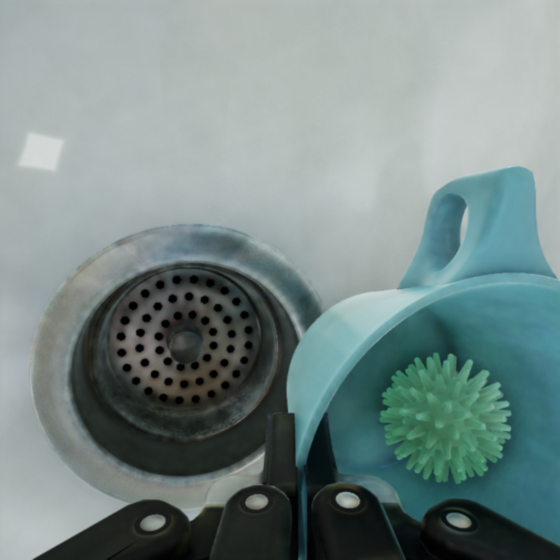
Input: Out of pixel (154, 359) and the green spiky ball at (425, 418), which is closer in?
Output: the green spiky ball at (425, 418)
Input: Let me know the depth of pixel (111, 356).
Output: ~25.2 centimeters
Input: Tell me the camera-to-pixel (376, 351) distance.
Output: ~19.0 centimeters
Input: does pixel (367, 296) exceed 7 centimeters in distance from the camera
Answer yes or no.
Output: yes
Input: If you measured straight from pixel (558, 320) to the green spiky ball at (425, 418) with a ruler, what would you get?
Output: ~4.7 centimeters
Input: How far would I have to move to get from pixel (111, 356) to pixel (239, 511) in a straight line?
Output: ~16.7 centimeters
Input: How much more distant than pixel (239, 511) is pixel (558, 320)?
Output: ~4.8 centimeters
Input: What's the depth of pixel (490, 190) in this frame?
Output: ~12.6 centimeters
